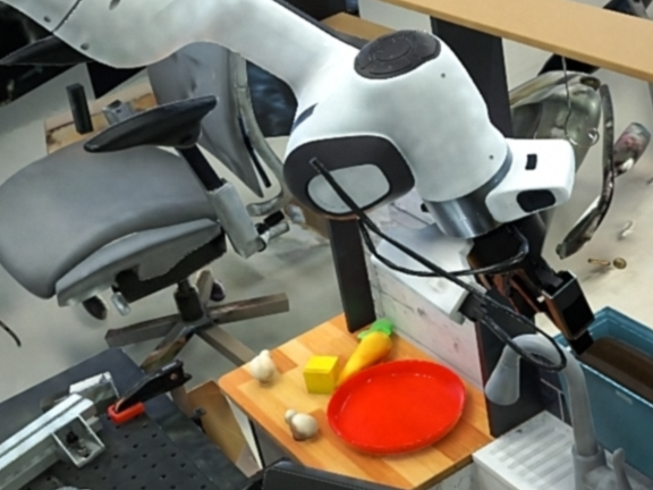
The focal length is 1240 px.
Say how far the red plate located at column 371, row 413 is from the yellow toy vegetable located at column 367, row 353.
~0.3 ft
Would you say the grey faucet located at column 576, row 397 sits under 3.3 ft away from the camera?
No
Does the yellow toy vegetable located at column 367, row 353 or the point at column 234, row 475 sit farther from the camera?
The yellow toy vegetable located at column 367, row 353
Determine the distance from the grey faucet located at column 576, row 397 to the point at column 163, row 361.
~5.0 ft
